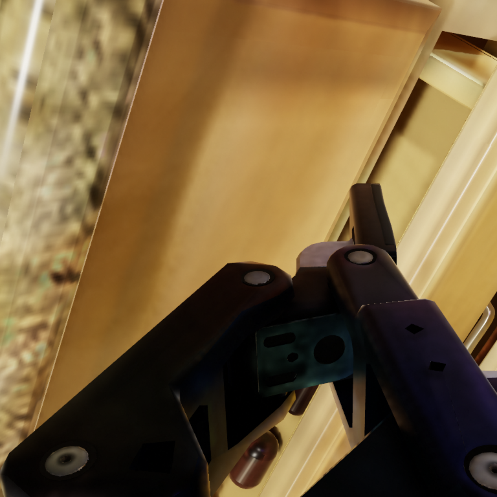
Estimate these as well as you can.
Question: how much distance between gripper fingers and the point at (211, 172)
In centimeters, please. Round it. Tell me briefly.
Answer: About 9 centimeters straight-line.

Question: How much should the claw move across and up or down to aim at the point at (279, 263)? In centimeters, please. Round it. Tell me briefly.
Answer: Move 4 centimeters to the left and 7 centimeters down to align with the point at (279, 263).

Question: Give the straight-line distance between the point at (466, 281) and the tool tip. In centimeters, please. Round it. Tell me briefly.
Answer: Approximately 20 centimeters.

